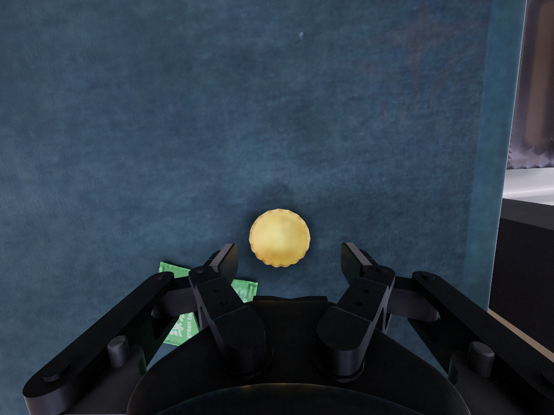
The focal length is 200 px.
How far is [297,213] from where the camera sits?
0.571 ft

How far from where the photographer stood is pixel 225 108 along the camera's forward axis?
0.16 metres

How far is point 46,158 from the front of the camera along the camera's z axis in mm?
173

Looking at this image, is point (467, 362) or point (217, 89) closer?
point (467, 362)

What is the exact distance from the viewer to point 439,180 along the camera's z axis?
0.16m

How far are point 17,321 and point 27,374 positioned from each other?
0.07 metres

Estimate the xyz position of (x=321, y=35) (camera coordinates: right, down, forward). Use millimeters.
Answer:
(32, -125, 147)

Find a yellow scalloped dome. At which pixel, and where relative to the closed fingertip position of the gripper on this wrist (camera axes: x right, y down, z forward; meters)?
(279,233), offset (-0.006, -0.012, 0.023)

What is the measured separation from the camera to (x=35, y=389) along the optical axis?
5.0 centimetres

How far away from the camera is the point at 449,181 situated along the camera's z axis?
6.44 inches

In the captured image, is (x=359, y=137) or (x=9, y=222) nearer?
(x=359, y=137)

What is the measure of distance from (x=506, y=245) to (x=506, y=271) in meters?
0.04

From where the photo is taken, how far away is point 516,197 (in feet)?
1.65

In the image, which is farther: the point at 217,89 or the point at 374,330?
the point at 217,89

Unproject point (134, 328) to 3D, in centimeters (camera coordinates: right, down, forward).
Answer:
(-5.2, 4.4, 7.4)

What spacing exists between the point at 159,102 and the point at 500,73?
25.6cm

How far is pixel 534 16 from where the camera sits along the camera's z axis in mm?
264

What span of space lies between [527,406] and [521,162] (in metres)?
0.41
